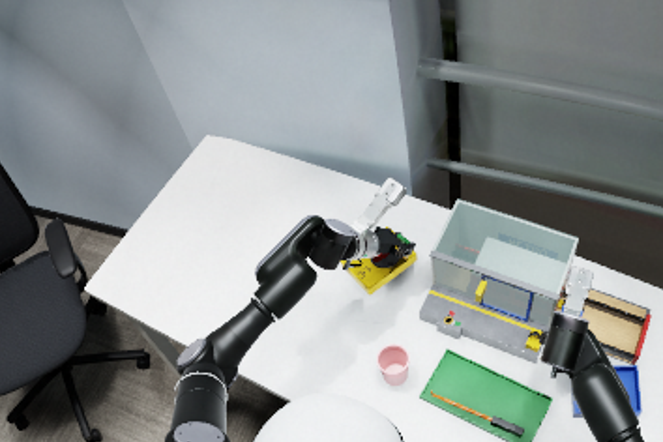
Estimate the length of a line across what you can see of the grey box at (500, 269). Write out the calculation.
Physical span ~ 27.5 cm
Edges: (477, 341), (517, 217)
Span in the image = sqrt((517 - 477)**2 + (341 - 217)**2) = 130 px
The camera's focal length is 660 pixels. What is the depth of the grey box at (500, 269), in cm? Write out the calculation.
Distance = focal length * physical span / span in the image = 660 * 27.5 / 130 = 139.6 cm
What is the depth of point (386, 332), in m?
1.428
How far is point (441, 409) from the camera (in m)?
1.298
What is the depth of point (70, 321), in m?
2.038
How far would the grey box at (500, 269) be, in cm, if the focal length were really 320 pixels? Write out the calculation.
Distance = focal length * physical span / span in the image = 320 * 27.5 / 130 = 67.7 cm
